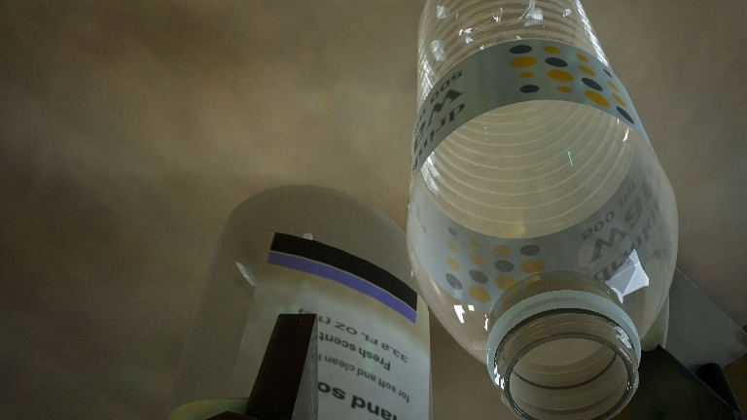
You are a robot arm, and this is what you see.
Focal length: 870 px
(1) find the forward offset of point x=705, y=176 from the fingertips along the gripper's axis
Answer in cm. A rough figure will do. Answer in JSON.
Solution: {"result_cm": 19}
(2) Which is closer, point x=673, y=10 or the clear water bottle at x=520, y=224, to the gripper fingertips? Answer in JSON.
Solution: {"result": "clear water bottle at x=520, y=224"}
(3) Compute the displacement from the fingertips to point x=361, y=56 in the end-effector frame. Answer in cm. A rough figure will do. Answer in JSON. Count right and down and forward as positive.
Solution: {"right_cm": -4, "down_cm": -2, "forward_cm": 18}
